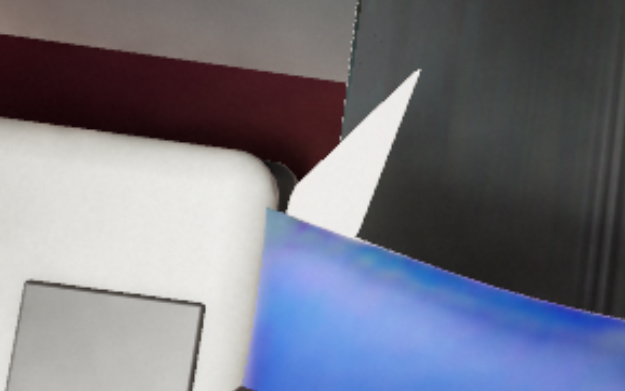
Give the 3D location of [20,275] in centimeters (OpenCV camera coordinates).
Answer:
(-23.8, 6.8, 71.6)

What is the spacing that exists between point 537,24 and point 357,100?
0.163ft

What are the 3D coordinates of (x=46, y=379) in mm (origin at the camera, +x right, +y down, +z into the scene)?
(-213, 150, 694)

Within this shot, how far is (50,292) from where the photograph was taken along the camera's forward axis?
705 mm

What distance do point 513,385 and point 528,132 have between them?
114mm

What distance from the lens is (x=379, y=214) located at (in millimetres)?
206

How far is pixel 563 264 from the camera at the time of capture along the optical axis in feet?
0.654

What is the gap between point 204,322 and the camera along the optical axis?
2.286 feet

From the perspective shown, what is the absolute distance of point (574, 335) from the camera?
103mm

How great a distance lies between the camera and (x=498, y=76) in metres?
0.208

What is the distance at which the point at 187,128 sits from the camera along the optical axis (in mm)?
934

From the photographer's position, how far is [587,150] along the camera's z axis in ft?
0.667

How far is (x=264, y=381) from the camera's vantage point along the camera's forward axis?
0.370ft

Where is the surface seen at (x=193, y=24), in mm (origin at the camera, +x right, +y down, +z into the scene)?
(-110, -161, 823)
